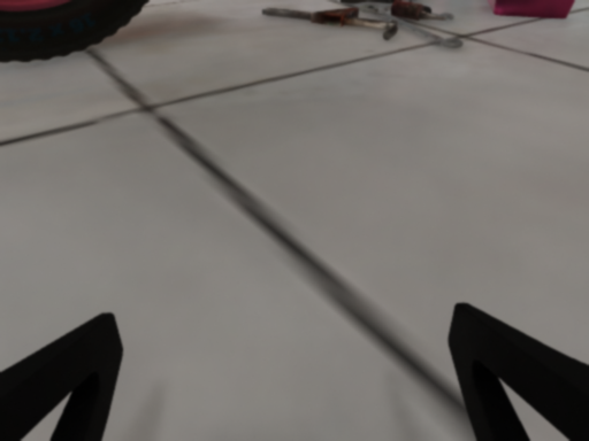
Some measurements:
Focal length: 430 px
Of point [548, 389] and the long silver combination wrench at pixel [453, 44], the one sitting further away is the long silver combination wrench at pixel [453, 44].
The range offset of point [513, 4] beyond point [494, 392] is 58.4 cm.
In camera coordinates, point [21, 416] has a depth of 7.4 cm.
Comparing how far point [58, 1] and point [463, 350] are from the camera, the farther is point [58, 1].
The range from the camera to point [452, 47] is 55.2 cm.
